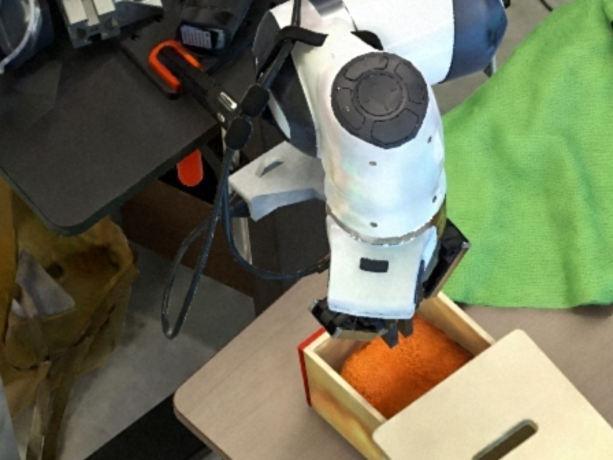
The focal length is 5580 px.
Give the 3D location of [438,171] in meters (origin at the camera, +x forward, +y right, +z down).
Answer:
(3.990, 0.094, -0.042)

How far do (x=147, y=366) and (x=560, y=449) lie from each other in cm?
101.5

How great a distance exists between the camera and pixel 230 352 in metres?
4.435

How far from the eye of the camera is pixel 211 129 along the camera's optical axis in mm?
4483

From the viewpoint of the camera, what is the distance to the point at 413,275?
4.031 m

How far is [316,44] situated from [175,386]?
1.262 m

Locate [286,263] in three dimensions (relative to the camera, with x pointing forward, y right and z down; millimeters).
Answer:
(4978, -18, 30)

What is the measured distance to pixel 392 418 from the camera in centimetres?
427.9

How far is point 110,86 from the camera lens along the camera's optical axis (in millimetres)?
4503

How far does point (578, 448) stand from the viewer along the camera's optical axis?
425.9 centimetres

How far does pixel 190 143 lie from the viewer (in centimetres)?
447.6

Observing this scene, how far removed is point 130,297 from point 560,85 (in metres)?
0.834

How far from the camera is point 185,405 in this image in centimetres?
441.5

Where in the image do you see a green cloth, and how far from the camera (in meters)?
(526,170), 4.490 meters
